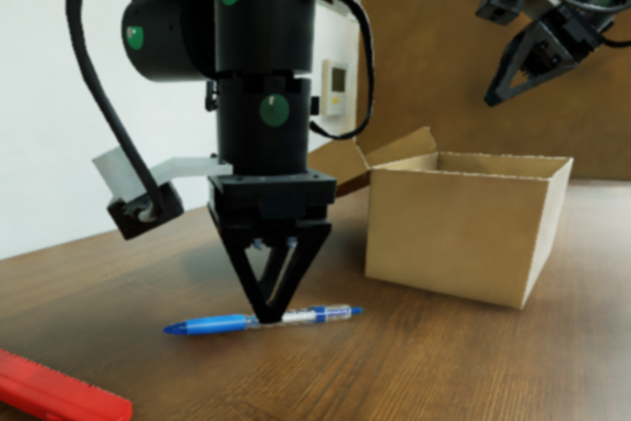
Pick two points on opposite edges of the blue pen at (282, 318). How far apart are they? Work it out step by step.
True size: about 14.5 cm
Opposite edges: (163, 330), (362, 310)
Size in pixels = sqrt((362 - 163)^2 + (330 - 310)^2) = 200 px
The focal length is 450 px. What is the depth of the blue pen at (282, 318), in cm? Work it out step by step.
Depth = focal length * true size / size in pixels = 450 * 14.5 / 200 = 32.6 cm
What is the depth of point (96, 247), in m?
0.52
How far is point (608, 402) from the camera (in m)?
0.24
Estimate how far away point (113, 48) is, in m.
0.55
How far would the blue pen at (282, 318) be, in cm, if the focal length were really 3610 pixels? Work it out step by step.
Depth = focal length * true size / size in pixels = 3610 * 14.5 / 200 = 261.7 cm
